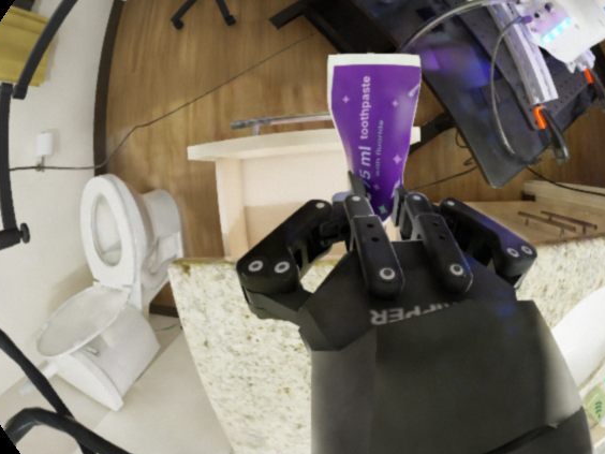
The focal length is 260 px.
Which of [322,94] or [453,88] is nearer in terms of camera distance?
[453,88]

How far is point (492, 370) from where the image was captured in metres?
0.030

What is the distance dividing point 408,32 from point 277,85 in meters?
0.824

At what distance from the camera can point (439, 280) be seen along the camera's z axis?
0.078 meters

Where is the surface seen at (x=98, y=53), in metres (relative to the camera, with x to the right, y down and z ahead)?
(-1.261, -1.037, 0.959)

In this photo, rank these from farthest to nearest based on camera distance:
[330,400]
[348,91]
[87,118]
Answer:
[87,118] → [348,91] → [330,400]

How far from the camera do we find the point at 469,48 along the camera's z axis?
0.961 feet

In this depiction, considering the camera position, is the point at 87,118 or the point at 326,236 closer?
the point at 326,236

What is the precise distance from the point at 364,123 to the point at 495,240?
90 millimetres

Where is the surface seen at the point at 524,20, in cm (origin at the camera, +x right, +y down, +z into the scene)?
(32.7, -31.0, 18.9)

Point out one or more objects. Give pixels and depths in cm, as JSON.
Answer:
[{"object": "toilet tank lid", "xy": [83, 372], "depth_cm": 49.9}, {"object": "purple toothpaste tube", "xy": [380, 89], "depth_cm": 12.1}, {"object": "toilet seat", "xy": [119, 276], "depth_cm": 82.8}]

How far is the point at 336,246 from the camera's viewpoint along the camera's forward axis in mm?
416

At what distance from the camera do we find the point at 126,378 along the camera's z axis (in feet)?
1.998

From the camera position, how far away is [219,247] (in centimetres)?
120.3

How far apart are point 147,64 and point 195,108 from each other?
1.612 feet

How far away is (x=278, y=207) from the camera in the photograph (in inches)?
16.36

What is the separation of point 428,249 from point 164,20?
1719mm

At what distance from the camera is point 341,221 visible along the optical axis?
124mm
